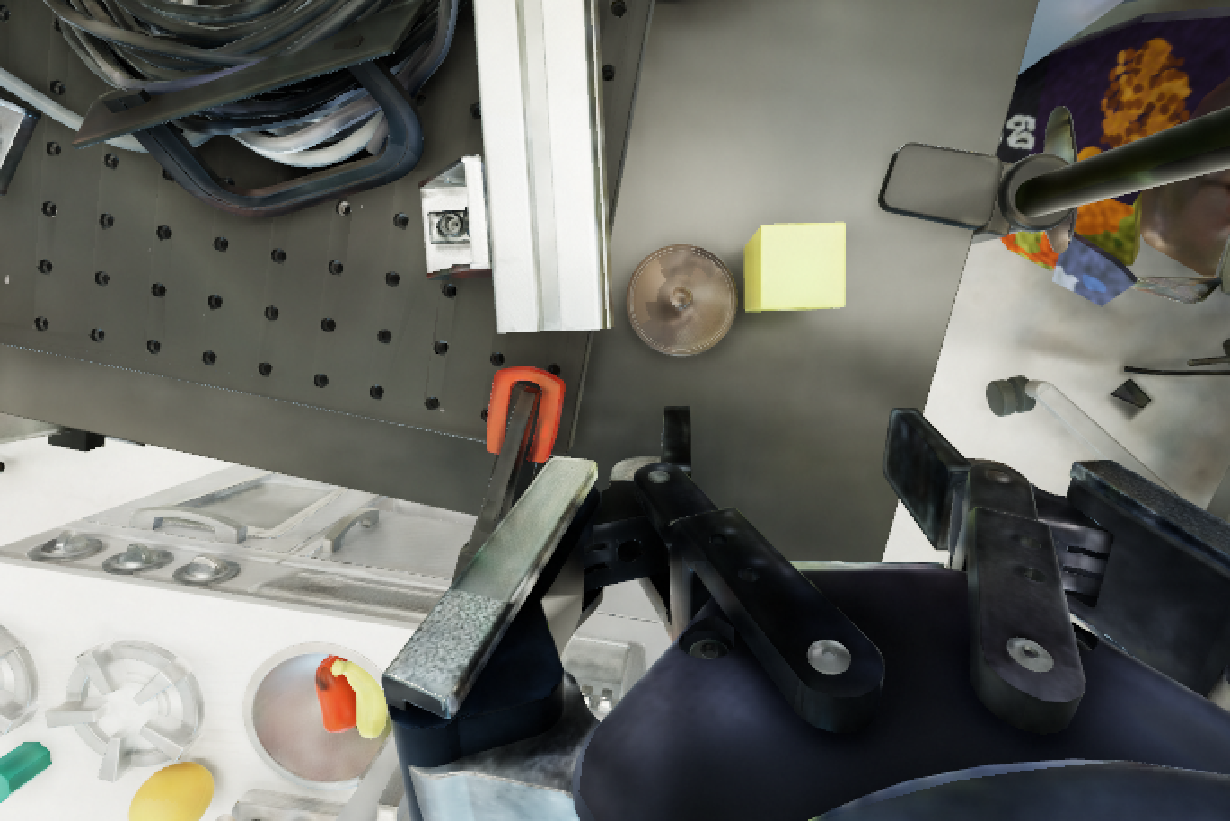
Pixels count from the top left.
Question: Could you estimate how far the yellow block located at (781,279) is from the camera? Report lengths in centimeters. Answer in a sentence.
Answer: The range from the camera to the yellow block located at (781,279) is 20.8 centimeters.

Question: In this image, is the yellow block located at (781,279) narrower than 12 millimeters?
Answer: no

